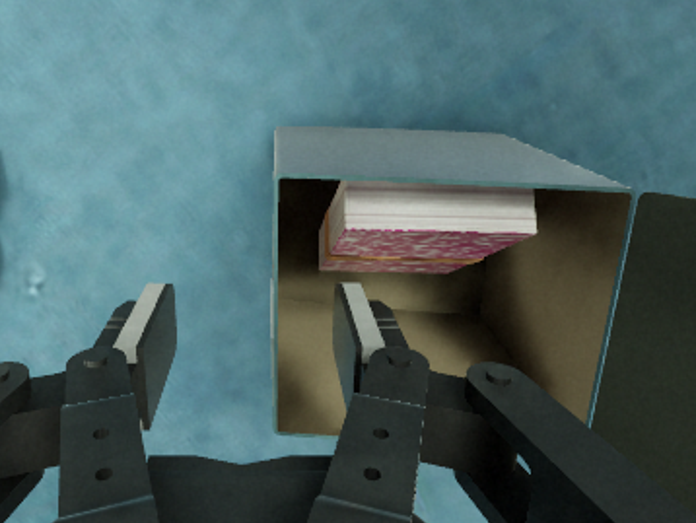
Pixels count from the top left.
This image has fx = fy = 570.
For alignment with point <504, 265>, is a left correction of the hand required? Return JSON. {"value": false}
Along the gripper's own up/down axis, how far is point <214, 356> from the gripper's pointing line, in cm? A rough figure will do. Return JSON. Positive means down. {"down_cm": 8}
Still short of point <214, 356> after the jaws advance 5.1 cm straight ahead? Return JSON. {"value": true}
How far ahead, along the approach direction, is point <504, 265> from the gripper fingers, in cm? A rough figure will do. Return JSON. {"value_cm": 9}
Right or left: which way to slide the gripper toward point <214, 356>? Return JSON. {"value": "left"}
